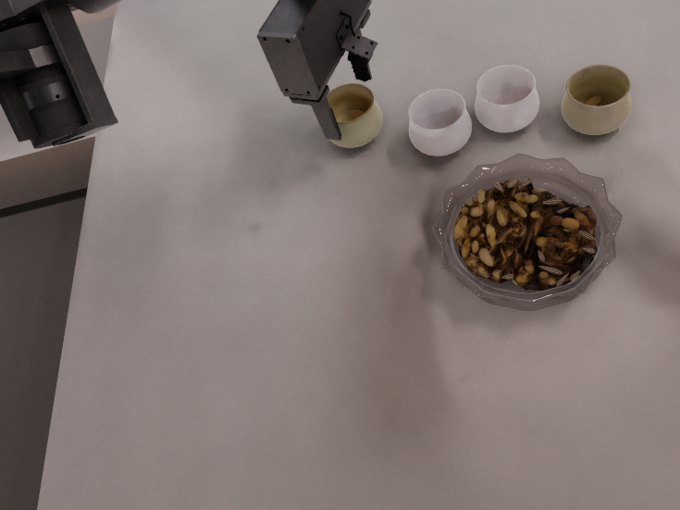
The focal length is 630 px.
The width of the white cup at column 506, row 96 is 2.9 in.
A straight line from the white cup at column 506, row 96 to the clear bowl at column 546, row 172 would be 6.0 in long.
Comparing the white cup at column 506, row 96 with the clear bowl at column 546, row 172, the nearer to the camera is the clear bowl.
